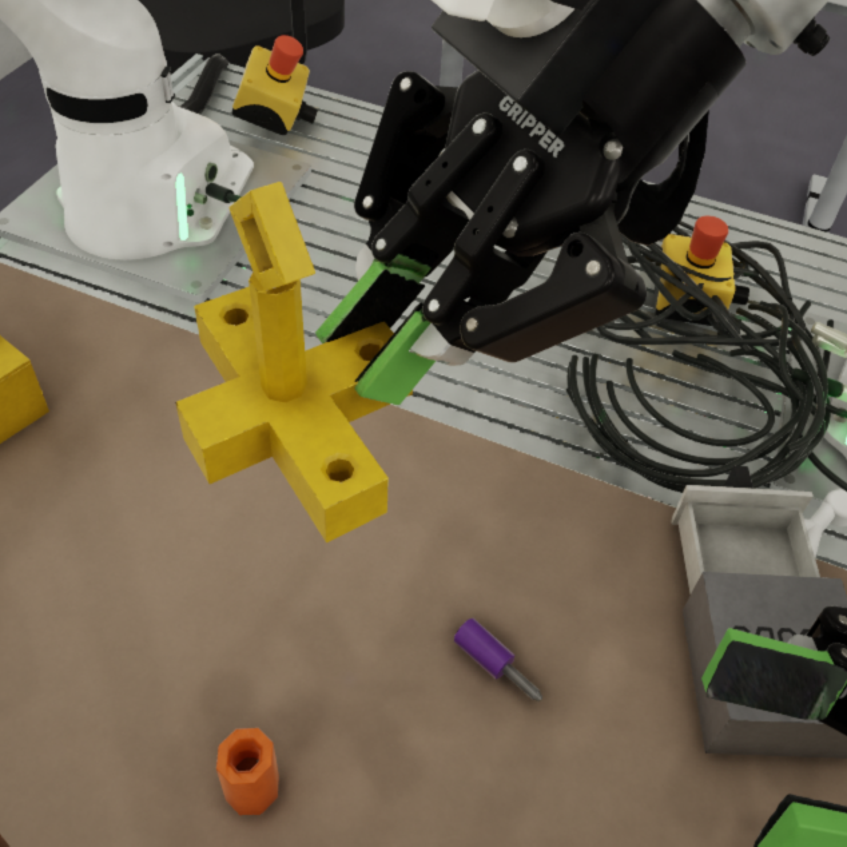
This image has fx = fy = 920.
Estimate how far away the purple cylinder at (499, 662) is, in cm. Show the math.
Physical size ~ 6.0 cm
Opposite edges: (460, 626), (540, 700)
Size in pixels = sqrt((540 - 460)**2 + (700 - 626)**2) = 109 px
Distance = focal length * physical size / size in pixels = 920 * 6.0 / 109 = 50.6 cm
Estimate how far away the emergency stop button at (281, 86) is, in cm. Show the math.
Physical size ~ 11.3 cm
Opposite edges: (268, 129), (297, 40)
Size in pixels = sqrt((297 - 268)**2 + (129 - 40)**2) = 94 px
Distance = focal length * physical size / size in pixels = 920 * 11.3 / 94 = 110.6 cm
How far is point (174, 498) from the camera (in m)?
0.596
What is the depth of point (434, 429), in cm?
65.5
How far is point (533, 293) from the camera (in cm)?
30.1
